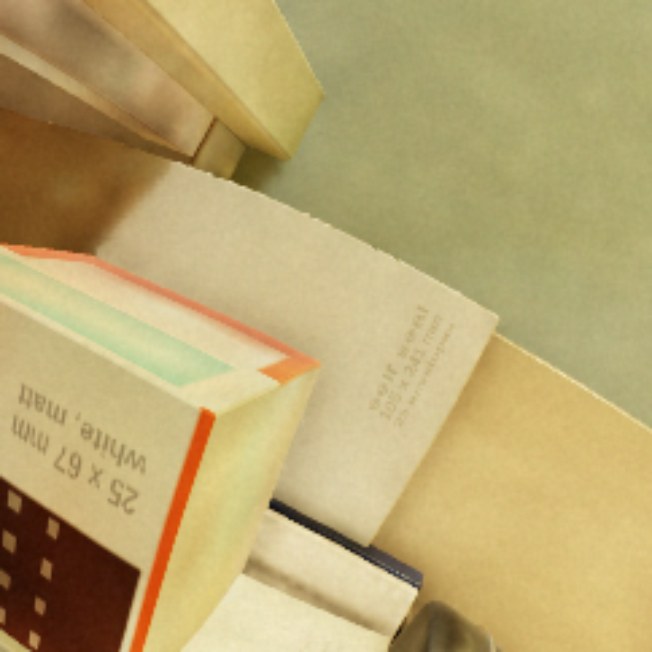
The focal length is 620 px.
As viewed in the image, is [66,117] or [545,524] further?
[66,117]

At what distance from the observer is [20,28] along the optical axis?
5.08 inches

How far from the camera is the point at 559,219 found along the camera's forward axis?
0.25 m

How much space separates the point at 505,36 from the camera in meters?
0.26

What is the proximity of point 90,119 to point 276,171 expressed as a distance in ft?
0.29

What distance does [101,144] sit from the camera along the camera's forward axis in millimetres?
218

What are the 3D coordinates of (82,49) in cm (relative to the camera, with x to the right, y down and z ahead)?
(-6.6, -8.0, 15.4)

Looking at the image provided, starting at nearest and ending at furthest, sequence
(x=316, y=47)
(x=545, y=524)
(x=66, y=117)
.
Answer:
(x=545, y=524), (x=66, y=117), (x=316, y=47)

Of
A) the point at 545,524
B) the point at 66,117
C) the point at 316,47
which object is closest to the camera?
the point at 545,524

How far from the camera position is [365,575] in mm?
186

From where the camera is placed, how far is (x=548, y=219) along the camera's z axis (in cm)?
25.5

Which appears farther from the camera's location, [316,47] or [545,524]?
[316,47]

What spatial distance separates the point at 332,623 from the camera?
171 mm

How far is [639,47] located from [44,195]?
268mm

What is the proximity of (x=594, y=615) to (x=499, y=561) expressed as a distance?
1.65 inches

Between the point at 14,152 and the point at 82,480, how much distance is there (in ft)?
0.60

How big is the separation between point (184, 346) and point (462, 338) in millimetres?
92

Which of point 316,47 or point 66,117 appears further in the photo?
point 316,47

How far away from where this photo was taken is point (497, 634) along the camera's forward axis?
0.19m

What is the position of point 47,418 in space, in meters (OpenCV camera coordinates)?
(-0.050, 0.015, 0.101)

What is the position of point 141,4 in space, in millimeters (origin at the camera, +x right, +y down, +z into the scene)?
(-44, -82, 136)

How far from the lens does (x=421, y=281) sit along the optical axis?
0.615ft

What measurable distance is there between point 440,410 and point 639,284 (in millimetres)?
126
